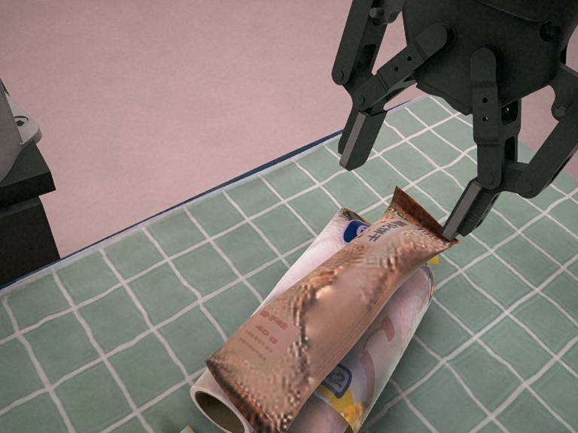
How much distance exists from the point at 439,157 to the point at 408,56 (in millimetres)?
301

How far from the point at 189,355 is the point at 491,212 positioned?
303 millimetres

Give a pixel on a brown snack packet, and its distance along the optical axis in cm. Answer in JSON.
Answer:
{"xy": [294, 357], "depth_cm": 33.4}

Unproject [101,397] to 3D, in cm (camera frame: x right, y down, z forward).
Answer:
(-12.5, 12.0, 38.7)

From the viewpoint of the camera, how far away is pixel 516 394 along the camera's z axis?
0.416 m

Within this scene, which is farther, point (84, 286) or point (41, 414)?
point (84, 286)

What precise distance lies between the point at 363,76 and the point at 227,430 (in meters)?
0.236

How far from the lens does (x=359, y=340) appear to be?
0.377 meters

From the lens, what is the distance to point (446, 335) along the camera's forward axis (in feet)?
1.452

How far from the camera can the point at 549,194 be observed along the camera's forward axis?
0.558 m

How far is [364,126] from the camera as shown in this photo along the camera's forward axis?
12.94 inches

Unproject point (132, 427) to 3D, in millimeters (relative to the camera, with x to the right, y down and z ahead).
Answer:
(-102, 137, 376)

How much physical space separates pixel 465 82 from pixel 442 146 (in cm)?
31.4

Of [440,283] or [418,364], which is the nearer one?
[418,364]

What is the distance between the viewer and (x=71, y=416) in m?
0.375

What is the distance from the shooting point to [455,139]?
1.973 feet

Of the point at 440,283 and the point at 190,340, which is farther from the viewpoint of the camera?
the point at 440,283

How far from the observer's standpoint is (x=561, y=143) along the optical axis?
10.43 inches
